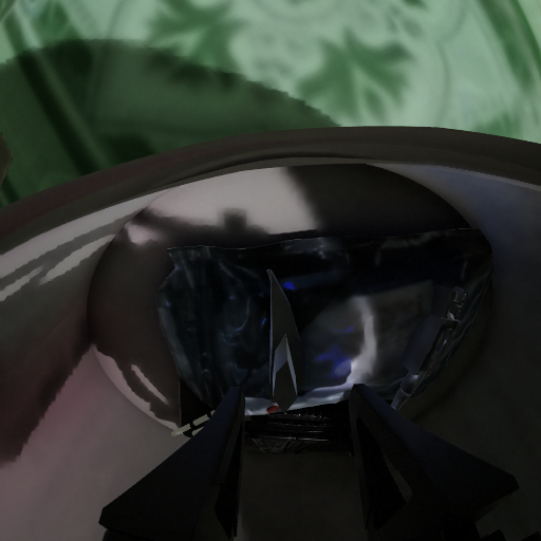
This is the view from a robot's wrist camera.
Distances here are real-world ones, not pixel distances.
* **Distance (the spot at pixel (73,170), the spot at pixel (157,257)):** 0.064 metres.
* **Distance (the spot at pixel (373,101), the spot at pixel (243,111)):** 0.054 metres.
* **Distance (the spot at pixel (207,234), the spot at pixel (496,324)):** 0.171 metres.
